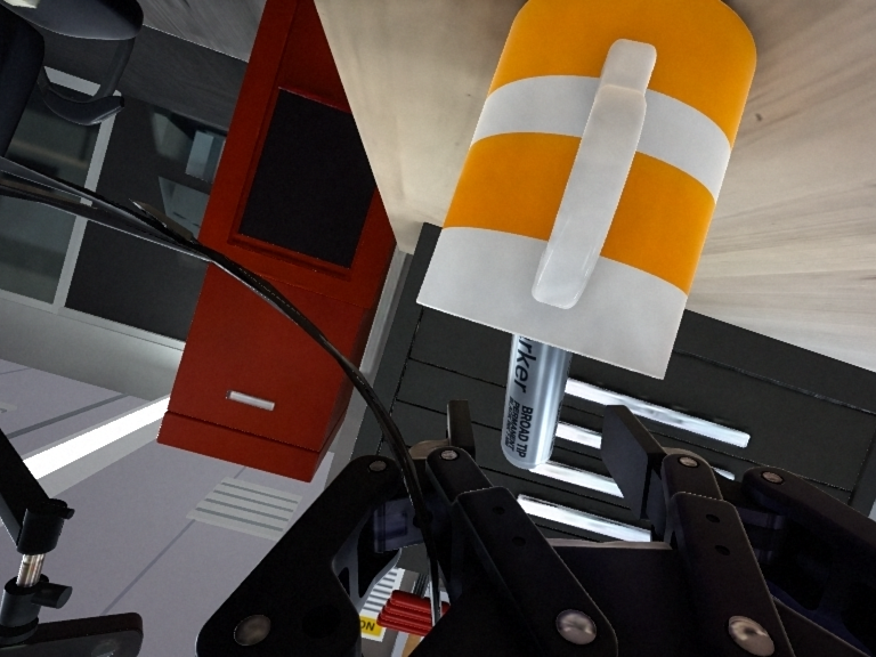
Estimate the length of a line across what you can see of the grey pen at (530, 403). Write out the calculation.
Physical size ≈ 2.0 cm
Endpoints: (505, 398), (561, 410)
Size in the image = √((561 − 505)² + (410 − 398)²) = 57 px
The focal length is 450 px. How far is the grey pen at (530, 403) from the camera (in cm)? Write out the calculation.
Depth = focal length × physical size / size in the image = 450 × 2.0 / 57 = 15.8 cm
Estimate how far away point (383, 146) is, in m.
0.284
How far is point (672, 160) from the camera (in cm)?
9.8
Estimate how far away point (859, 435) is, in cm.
59.4
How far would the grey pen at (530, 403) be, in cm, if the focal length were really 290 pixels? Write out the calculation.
Depth = focal length × physical size / size in the image = 290 × 2.0 / 57 = 10.2 cm
